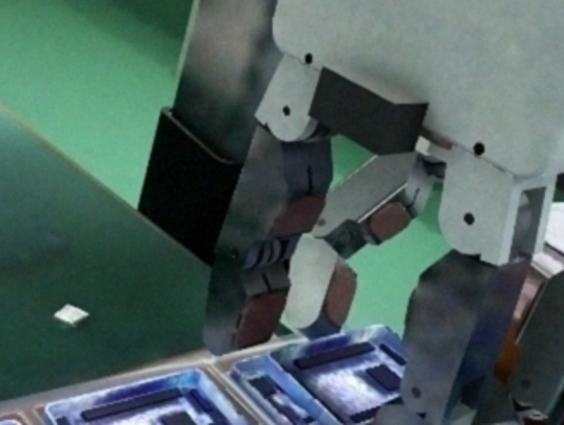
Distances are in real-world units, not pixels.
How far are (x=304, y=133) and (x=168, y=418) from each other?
0.182m

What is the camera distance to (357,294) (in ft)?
7.889

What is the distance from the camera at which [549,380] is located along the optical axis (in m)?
0.409

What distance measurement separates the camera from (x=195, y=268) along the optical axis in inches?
26.84

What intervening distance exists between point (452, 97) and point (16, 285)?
362mm

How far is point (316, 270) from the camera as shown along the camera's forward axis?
484 mm

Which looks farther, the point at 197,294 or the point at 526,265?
the point at 197,294

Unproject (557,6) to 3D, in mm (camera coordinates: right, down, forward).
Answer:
(98, -73, 310)

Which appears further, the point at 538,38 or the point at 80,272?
the point at 80,272

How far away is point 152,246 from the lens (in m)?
0.694

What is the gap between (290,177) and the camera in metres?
0.419

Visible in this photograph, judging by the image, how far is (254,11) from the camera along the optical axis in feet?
2.691

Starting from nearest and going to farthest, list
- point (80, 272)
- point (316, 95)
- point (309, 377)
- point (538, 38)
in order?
point (538, 38), point (316, 95), point (309, 377), point (80, 272)

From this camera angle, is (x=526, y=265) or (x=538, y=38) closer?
(x=538, y=38)

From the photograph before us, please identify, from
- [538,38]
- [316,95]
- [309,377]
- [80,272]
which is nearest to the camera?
[538,38]

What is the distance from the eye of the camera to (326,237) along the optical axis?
0.492 m

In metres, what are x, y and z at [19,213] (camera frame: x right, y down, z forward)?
(-0.203, 0.001, 0.682)

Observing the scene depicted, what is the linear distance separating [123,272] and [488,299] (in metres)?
0.356

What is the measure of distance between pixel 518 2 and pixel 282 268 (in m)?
0.203

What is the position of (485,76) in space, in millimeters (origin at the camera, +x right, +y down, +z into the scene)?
(78, -52, 333)

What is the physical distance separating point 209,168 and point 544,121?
0.580m

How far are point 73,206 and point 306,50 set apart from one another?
1.230 ft

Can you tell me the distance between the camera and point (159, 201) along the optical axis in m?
0.954
